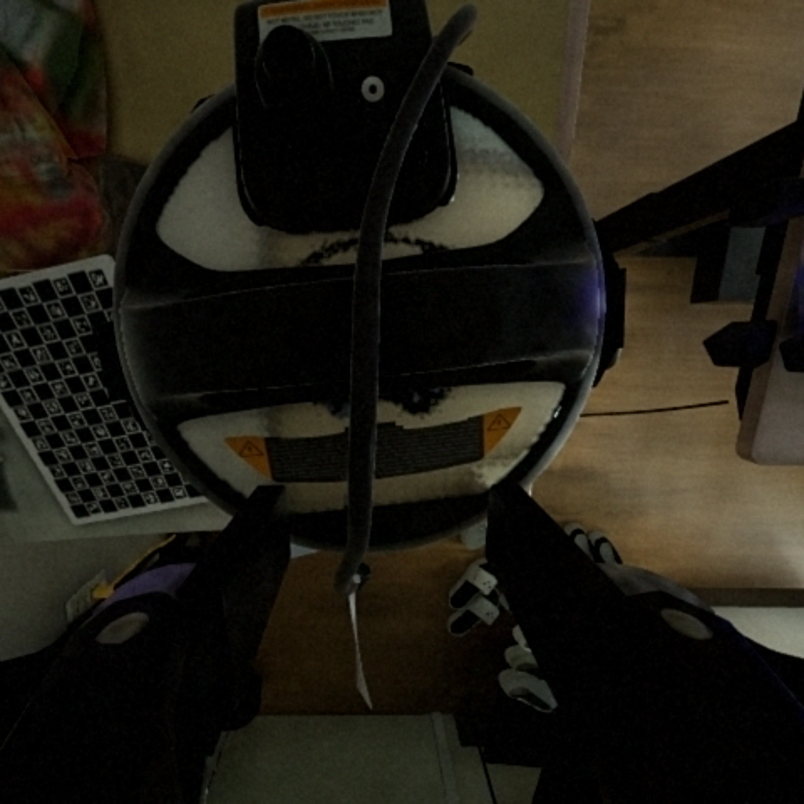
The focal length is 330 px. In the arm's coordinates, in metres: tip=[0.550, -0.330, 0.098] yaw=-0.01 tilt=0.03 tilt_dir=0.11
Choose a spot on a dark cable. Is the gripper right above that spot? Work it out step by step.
Dark cable: at (439, 54)
Going straight down, the gripper lands at: (377, 439)
Error right in the picture ~ 0.020 m
Error up in the picture ~ 0.143 m
Picture right, in the arm's axes = (cos(yaw), sin(yaw)) = (cos(-0.01), sin(-0.01)) = (1.000, -0.010)
Picture up, in the arm's axes = (-sin(yaw), cos(yaw)) = (0.010, 1.000)
Move = error right * picture right + error up * picture up = 0.020 * (1.000, -0.010) + 0.143 * (0.010, 1.000) = (0.021, 0.143) m
Goal = tip + move = (0.550, -0.330) + (0.021, 0.143) = (0.571, -0.187) m
Length of the move = sqrt(0.021**2 + 0.143**2) = 0.145 m
Lined up (within 0.02 m)? 0.145 >= 0.02, so no
